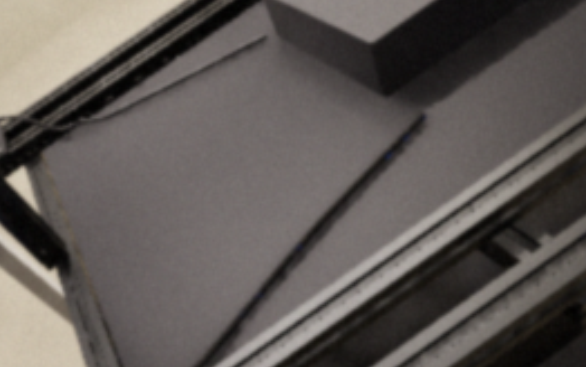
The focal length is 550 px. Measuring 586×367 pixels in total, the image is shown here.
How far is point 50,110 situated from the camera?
82.7 centimetres

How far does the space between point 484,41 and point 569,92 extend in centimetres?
11.5

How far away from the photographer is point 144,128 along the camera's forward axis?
0.713m

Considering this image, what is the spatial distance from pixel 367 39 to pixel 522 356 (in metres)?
0.535

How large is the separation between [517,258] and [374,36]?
0.243m

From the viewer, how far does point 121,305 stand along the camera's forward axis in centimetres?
51.3

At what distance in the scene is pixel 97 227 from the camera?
606 millimetres

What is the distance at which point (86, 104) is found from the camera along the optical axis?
77.5 centimetres

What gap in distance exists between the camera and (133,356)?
1.533ft

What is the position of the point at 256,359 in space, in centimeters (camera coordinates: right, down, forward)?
(-2.9, 13.2, 41.0)

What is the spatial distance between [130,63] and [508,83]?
512mm

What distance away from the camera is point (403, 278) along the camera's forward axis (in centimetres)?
42.1

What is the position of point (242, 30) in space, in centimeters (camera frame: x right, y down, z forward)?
(-7.7, -22.1, 80.0)

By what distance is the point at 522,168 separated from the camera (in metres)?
0.459

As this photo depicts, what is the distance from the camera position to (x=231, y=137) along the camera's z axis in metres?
0.637

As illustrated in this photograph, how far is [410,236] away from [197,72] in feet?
1.409

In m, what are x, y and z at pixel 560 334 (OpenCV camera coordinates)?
(0.371, 0.217, 0.857)

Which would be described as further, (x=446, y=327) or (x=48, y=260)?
(x=48, y=260)

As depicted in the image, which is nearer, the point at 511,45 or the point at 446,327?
the point at 446,327

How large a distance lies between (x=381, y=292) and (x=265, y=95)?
0.332 meters
